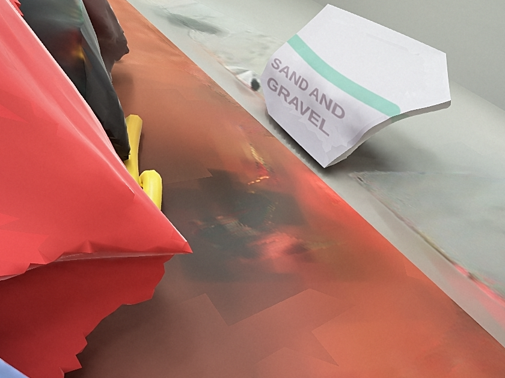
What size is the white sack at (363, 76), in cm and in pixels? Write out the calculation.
Real size ≈ 39.1 cm
Edges: (295, 140), (408, 36)
Apparent size = √((408 − 295)² + (140 − 36)²) = 154 px
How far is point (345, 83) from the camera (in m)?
0.87
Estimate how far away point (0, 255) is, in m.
0.11
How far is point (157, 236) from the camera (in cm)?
16.1
